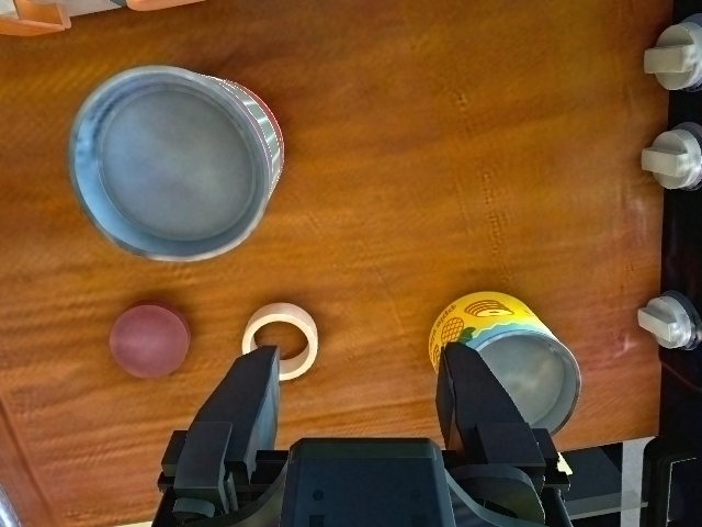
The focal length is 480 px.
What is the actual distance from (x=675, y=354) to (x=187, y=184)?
284 millimetres

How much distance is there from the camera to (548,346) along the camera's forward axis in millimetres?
241

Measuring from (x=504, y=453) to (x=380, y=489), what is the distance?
0.147ft

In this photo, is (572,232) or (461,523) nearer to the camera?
(461,523)

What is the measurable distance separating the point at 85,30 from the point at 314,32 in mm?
106

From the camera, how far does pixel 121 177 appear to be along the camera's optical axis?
0.176m

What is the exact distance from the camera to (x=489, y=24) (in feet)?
0.763

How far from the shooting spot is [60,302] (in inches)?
10.41

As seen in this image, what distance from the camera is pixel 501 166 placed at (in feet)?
0.838

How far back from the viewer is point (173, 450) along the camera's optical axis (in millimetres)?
120

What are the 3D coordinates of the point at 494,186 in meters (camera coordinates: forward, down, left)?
(0.259, -0.042, -0.077)

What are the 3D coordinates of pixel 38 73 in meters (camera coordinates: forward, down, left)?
(0.227, -0.090, 0.147)

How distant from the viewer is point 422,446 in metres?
0.088

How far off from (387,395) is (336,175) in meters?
0.139

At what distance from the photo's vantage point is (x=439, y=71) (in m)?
0.238

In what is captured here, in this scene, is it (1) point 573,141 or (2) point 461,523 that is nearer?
(2) point 461,523
